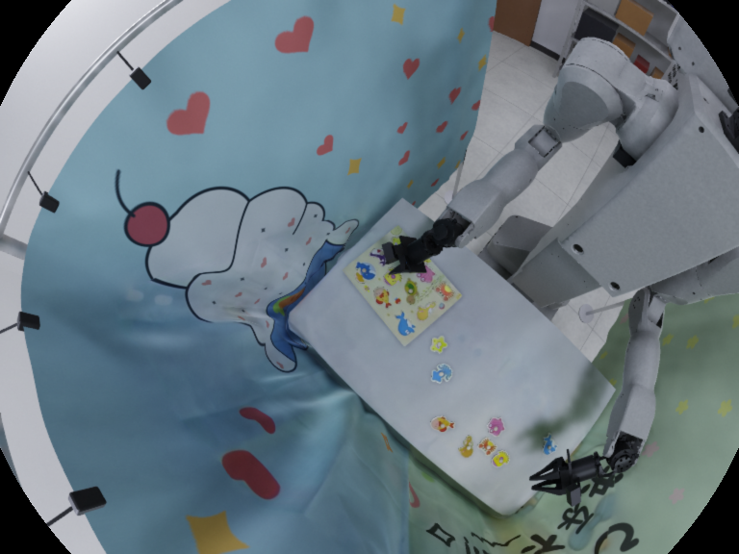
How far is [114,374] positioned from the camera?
0.621 feet

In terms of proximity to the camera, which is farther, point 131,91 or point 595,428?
point 595,428

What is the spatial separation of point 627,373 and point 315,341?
2.853 feet

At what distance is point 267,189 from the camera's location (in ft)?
1.52

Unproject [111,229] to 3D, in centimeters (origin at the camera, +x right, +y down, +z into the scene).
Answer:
(-32.9, -6.1, 24.7)

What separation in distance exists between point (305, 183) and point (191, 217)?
24.5 cm

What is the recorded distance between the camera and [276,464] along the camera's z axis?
29.5 centimetres

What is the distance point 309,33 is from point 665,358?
1157mm

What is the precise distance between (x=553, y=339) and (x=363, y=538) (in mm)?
756

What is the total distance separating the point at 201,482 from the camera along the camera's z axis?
0.18 meters

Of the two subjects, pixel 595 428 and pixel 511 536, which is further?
pixel 595 428

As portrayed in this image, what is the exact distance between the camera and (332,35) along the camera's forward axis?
1.016 feet

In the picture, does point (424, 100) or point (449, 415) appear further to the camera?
point (449, 415)

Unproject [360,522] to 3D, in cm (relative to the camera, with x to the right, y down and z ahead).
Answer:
(-1.1, 29.8, 24.8)

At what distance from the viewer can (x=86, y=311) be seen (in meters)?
0.22

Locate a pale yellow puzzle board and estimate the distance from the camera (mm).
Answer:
(401, 324), 792 mm

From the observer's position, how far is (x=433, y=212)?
1664mm

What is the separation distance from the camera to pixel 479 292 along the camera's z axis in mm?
783
